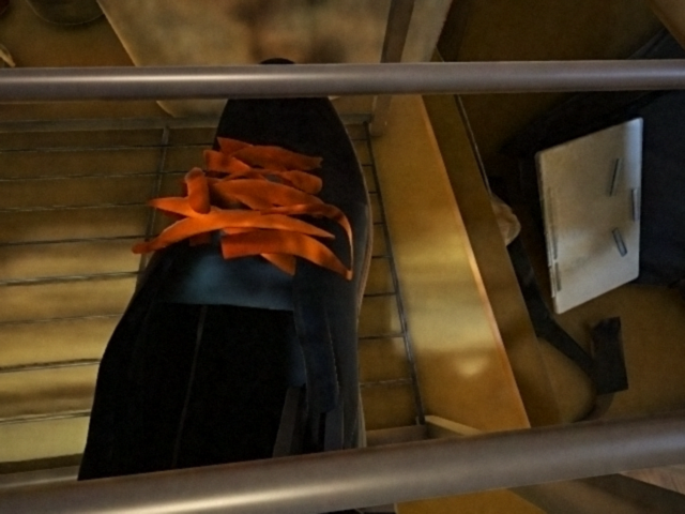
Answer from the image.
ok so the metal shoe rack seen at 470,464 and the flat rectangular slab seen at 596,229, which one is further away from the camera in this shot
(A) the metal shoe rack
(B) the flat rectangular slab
(B)
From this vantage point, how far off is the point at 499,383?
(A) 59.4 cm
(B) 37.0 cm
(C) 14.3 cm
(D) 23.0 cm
(D)
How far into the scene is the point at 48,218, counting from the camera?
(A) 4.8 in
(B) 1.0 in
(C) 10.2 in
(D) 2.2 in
(C)
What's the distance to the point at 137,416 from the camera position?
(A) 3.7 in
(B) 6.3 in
(A)
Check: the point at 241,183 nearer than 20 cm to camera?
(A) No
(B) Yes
(B)
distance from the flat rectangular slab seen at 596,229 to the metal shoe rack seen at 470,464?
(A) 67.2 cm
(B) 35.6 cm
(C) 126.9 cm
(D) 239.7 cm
(A)
